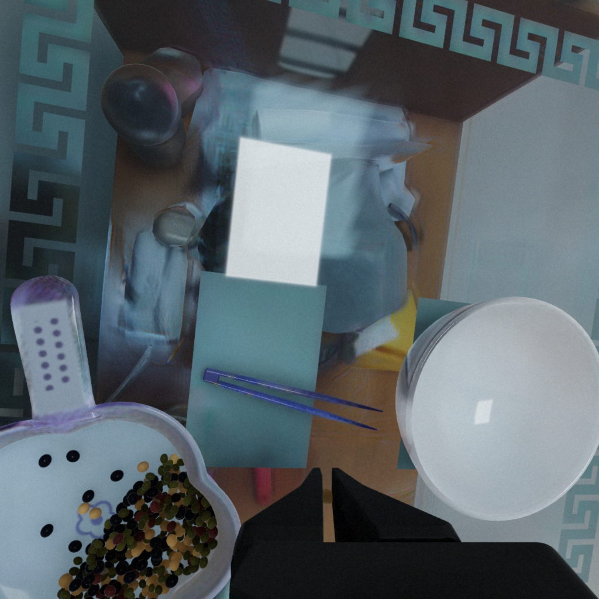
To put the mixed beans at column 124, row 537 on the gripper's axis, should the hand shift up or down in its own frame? down
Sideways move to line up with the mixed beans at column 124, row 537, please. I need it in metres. 0.108 to the left
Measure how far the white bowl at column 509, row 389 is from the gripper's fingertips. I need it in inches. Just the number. 6.1
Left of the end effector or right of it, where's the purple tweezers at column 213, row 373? left
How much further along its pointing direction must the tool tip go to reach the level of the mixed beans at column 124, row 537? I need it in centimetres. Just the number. 4.0
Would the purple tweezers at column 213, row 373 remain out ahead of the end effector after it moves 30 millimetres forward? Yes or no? yes
